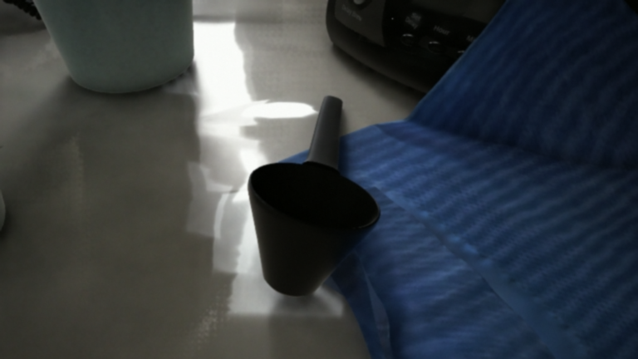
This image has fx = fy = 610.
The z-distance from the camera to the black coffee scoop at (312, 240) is 14.1 cm.
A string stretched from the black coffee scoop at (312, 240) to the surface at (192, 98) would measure 13.3 cm.
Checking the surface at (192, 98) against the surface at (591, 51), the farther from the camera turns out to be the surface at (192, 98).
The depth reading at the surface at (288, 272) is 15.2 cm.
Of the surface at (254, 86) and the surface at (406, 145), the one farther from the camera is the surface at (254, 86).
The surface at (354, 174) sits 20.9 cm from the camera.
